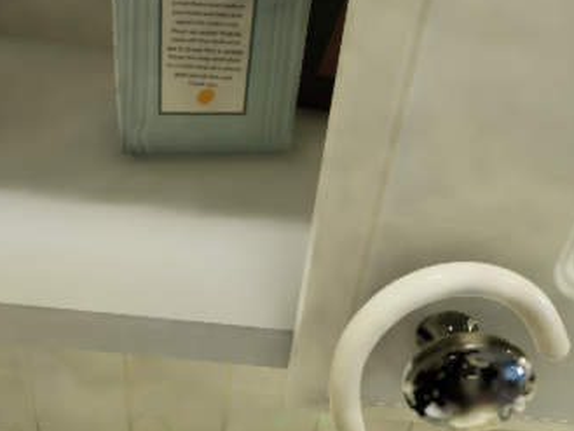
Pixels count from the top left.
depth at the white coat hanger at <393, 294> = 0.111 metres
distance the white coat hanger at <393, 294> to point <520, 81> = 0.050 metres
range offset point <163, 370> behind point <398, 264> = 0.452 metres
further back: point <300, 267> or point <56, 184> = Point <56, 184>
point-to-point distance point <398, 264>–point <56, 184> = 0.165 metres
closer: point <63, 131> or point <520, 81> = Point <520, 81>
